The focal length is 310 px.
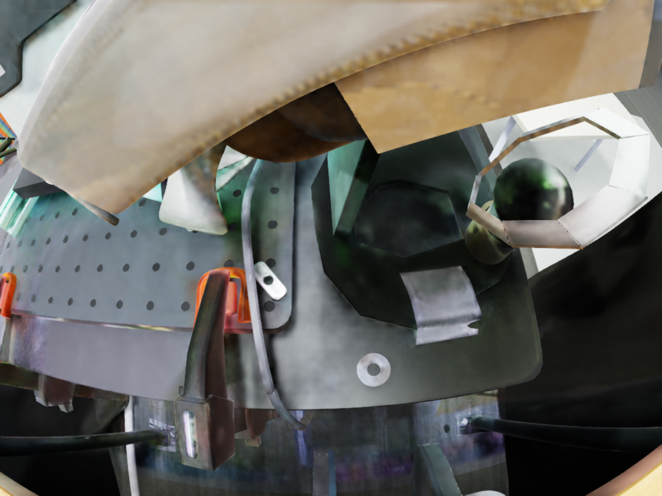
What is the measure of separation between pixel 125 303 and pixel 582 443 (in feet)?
2.209

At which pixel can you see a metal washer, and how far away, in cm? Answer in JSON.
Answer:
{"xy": [375, 359], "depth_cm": 16.2}

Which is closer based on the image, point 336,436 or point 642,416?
point 642,416

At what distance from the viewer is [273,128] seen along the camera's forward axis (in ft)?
0.214

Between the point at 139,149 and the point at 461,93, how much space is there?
6.1 centimetres

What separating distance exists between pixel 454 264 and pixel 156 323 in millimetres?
182

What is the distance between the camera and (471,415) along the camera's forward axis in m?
0.833

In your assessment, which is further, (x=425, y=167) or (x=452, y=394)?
(x=425, y=167)

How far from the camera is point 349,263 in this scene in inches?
7.21

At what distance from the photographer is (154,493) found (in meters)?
0.740

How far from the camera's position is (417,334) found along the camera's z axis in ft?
0.553

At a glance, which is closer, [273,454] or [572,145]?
[273,454]

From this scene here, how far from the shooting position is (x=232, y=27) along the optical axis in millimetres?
31

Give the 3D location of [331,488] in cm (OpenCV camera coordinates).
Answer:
(0.0, 6.6, 6.8)

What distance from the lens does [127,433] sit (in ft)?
2.185

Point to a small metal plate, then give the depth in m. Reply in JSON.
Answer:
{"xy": [275, 290], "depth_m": 0.167}

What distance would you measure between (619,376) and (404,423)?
647 mm

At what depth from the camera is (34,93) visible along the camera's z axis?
110 mm

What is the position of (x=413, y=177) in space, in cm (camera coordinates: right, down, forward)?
(5.7, -4.9, 20.9)
